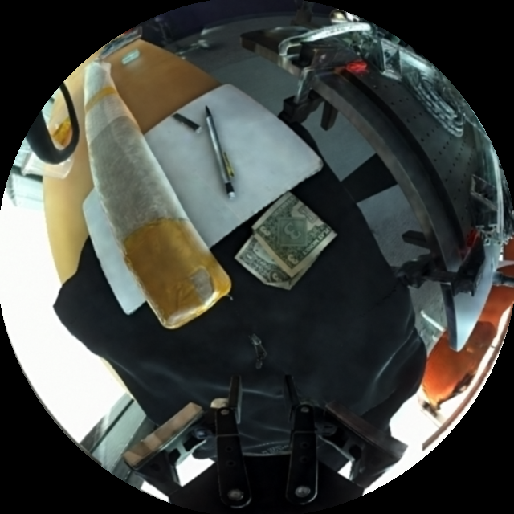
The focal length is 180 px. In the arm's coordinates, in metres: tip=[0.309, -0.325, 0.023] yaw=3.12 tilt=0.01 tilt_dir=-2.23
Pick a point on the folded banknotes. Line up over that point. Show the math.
Folded banknotes: pixel (281, 245)
Spot straight below the gripper: (261, 355)
Error right in the picture ≈ 0.020 m
Error up in the picture ≈ 0.115 m
Picture right, in the arm's axes = (cos(yaw), sin(yaw)) = (cos(3.12), sin(3.12)) = (-1.000, 0.022)
Picture up, in the arm's axes = (-sin(yaw), cos(yaw)) = (-0.022, -1.000)
Move = error right × picture right + error up × picture up = 0.020 × (-1.000, 0.022) + 0.115 × (-0.022, -1.000) = (-0.023, -0.115) m
Target = tip + move = (0.309, -0.325) + (-0.023, -0.115) = (0.286, -0.440) m
Length of the move = √((-0.023)² + (-0.115)²) = 0.117 m
Lined up to begin with (within 0.02 m)? 0.117 ≥ 0.02, so no
